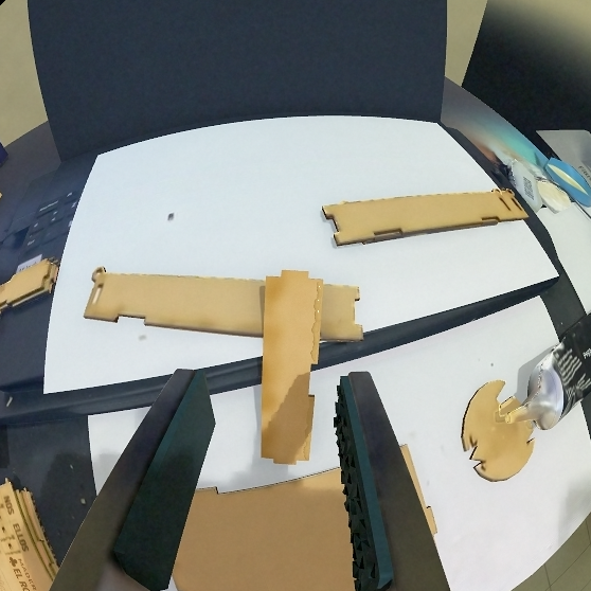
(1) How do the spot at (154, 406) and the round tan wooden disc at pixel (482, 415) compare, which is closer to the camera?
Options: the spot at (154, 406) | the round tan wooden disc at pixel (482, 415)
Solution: the spot at (154, 406)
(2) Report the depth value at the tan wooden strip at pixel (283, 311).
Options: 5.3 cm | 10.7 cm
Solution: 10.7 cm
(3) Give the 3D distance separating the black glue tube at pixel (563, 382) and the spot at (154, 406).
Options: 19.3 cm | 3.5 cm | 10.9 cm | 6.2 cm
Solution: 19.3 cm
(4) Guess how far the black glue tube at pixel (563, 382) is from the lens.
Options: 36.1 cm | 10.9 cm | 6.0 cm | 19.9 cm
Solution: 10.9 cm
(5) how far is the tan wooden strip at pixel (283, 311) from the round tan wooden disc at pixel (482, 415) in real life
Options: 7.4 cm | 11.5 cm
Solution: 11.5 cm
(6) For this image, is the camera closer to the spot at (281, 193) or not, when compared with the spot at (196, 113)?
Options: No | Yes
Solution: Yes
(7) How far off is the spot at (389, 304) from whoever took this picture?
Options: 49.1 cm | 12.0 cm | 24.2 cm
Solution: 12.0 cm
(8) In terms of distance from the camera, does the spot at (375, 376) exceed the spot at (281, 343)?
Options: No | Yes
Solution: Yes
